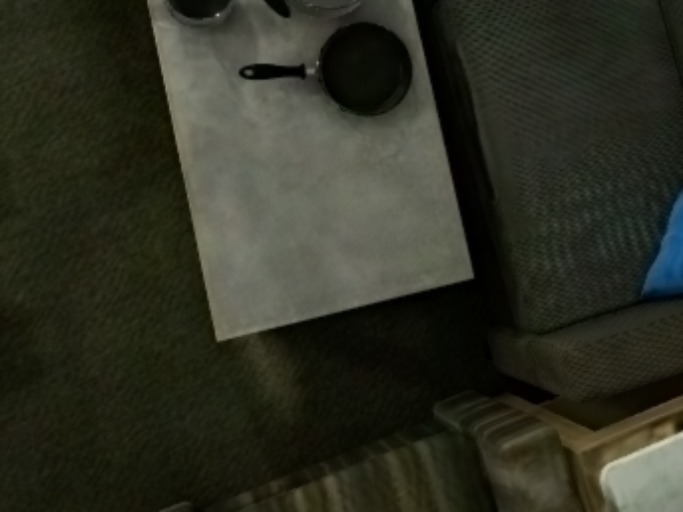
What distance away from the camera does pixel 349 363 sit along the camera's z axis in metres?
2.523

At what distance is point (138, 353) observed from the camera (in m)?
2.448

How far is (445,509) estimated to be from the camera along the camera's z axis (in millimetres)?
2095

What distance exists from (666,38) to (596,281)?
605mm

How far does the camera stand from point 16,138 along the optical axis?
7.877 ft

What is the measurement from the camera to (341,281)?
81.24 inches

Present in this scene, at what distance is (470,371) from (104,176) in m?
1.055

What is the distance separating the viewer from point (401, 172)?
208.0cm

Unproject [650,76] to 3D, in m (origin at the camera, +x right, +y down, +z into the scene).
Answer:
(0.728, -0.420, 2.201)

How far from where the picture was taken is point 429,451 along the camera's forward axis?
2126mm

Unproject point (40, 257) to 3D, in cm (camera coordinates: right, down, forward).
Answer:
(-71.6, -0.3, 241.3)

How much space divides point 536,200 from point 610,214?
0.180m

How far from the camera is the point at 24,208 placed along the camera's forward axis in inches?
94.72
